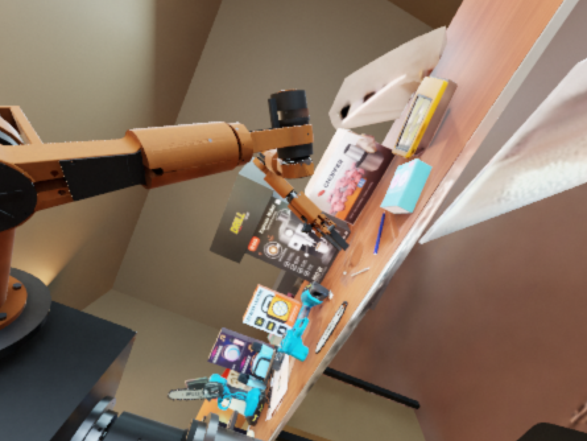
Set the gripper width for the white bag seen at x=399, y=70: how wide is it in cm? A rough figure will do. 21 centimeters
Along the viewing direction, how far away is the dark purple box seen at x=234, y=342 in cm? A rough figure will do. 124 centimeters
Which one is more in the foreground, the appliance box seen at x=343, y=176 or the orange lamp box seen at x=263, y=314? The appliance box
